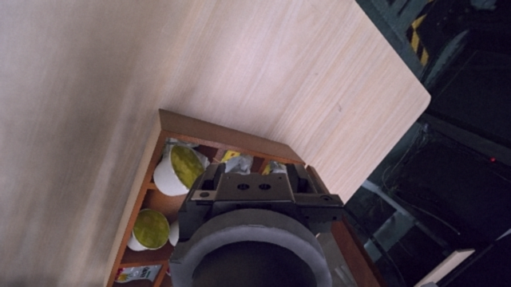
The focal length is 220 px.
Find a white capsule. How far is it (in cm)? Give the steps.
Location: (172, 181)
Opposite edges: (161, 192), (194, 151)
Size in the image = sqrt((194 - 161)**2 + (192 - 151)**2) = 53 px
Actual size ~ 5.1 cm
Depth = focal length * actual size / size in the image = 220 * 5.1 / 53 = 21.2 cm
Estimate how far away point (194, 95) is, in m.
0.243
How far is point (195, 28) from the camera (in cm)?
20.9
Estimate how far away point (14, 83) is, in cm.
17.9
